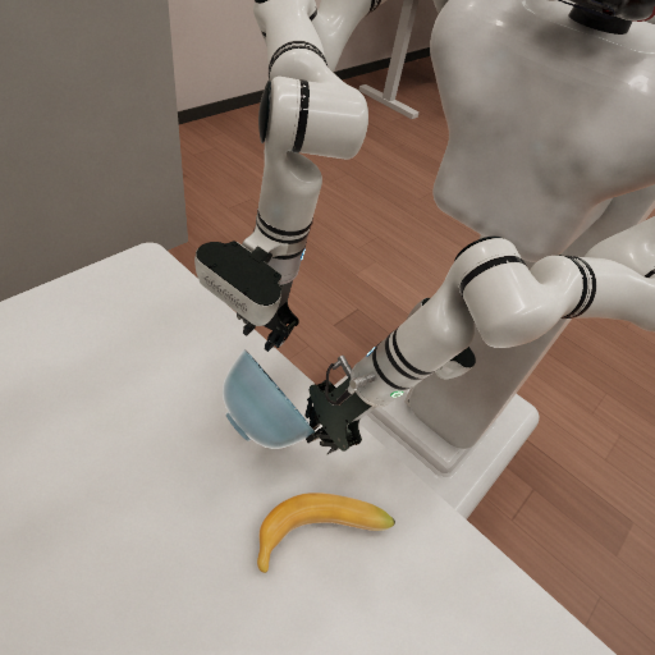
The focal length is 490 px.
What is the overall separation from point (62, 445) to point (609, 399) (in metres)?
1.91

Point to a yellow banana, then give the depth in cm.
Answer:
(375, 521), 66.7 cm

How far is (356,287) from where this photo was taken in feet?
7.01

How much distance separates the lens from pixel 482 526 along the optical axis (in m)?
1.49

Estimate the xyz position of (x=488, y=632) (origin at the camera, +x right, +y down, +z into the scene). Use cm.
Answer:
(20.6, 39.1, 62.8)

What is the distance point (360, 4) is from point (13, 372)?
0.73 meters

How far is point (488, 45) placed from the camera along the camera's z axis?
1.842 ft

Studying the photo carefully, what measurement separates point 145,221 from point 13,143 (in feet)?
1.85

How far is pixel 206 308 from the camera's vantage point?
0.93 m

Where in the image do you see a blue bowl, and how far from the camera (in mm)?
[276,416], 595 mm

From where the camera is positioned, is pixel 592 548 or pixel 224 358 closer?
pixel 224 358

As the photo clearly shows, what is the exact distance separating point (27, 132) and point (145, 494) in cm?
126.5

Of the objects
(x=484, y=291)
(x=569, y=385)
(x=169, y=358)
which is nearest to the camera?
(x=484, y=291)

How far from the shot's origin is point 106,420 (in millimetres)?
749

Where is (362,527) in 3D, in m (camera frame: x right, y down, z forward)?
(0.049, 0.277, 0.678)

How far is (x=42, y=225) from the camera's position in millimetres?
1642

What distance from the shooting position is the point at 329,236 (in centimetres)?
235.4

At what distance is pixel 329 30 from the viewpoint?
0.56 metres

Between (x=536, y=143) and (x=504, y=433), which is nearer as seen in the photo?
(x=536, y=143)
